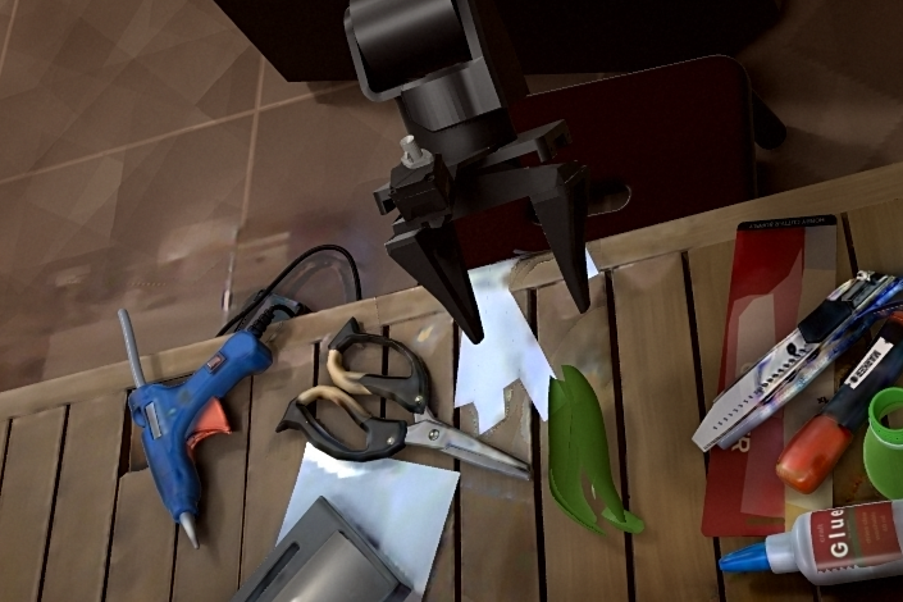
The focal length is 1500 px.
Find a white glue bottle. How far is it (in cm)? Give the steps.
Position in the image: (889, 530)
Endpoints: (852, 505), (863, 580)
Size in the image = sqrt((863 - 852)**2 + (580 - 505)**2) = 76 px
True size ~ 3.7 cm
Distance from the camera = focal length * true size / size in the image = 1500 * 3.7 / 76 = 73.0 cm
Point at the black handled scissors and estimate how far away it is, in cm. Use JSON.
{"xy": [420, 433], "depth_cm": 93.5}
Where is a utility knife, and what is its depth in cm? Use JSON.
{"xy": [757, 397], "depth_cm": 84.3}
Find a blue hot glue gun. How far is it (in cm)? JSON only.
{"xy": [176, 439], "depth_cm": 99.1}
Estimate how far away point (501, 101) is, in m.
0.792
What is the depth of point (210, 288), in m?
1.580
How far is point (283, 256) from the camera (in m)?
1.560
